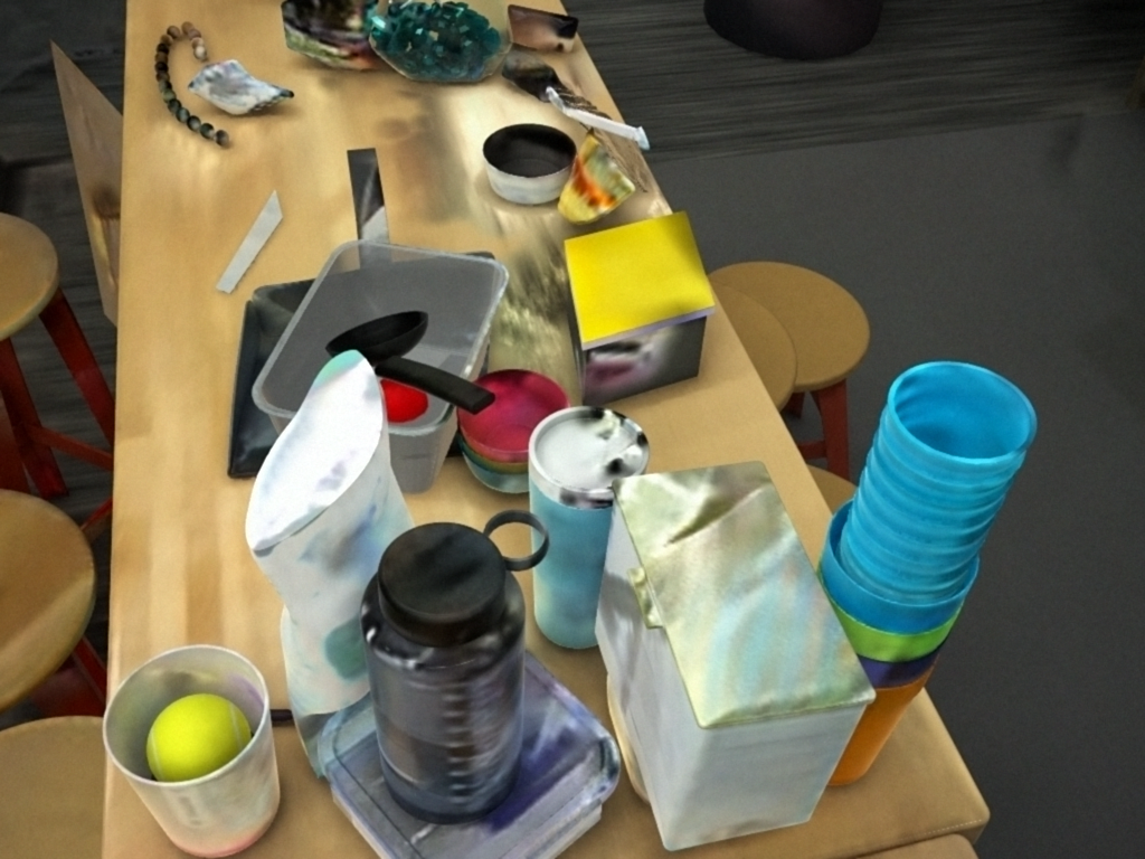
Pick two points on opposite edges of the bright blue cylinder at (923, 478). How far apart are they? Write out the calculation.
Real size ≈ 7.3 cm
Edge pixels: (868, 452), (996, 513)
Apparent size = √((996 - 868)² + (513 - 452)²) = 142 px
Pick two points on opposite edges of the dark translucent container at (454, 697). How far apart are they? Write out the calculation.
Real size ≈ 8.6 cm
Edge pixels: (371, 698), (523, 697)
Apparent size = √((523 - 371)² + (698 - 697)²) = 152 px
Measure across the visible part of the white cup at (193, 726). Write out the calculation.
Real size ≈ 14.0 cm
Edge pixels: (145, 662), (268, 826)
Apparent size = √((268 - 145)² + (826 - 662)²) = 205 px
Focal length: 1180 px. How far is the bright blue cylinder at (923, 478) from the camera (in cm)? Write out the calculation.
Distance = focal length × real size / apparent size = 1180 × 7.3 / 142 = 60.7 cm
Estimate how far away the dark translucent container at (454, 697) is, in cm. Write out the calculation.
Distance = focal length × real size / apparent size = 1180 × 8.6 / 152 = 66.8 cm
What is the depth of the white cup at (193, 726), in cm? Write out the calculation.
Distance = focal length × real size / apparent size = 1180 × 14.0 / 205 = 80.6 cm
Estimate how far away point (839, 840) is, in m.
0.81
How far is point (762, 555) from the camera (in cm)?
71.0
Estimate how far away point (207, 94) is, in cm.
142.4
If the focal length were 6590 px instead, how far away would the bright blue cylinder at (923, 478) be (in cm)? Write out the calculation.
Distance = focal length × real size / apparent size = 6590 × 7.3 / 142 = 338.8 cm
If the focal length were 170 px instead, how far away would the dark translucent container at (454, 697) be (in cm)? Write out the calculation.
Distance = focal length × real size / apparent size = 170 × 8.6 / 152 = 9.6 cm
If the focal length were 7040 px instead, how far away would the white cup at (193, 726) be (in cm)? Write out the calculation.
Distance = focal length × real size / apparent size = 7040 × 14.0 / 205 = 480.8 cm
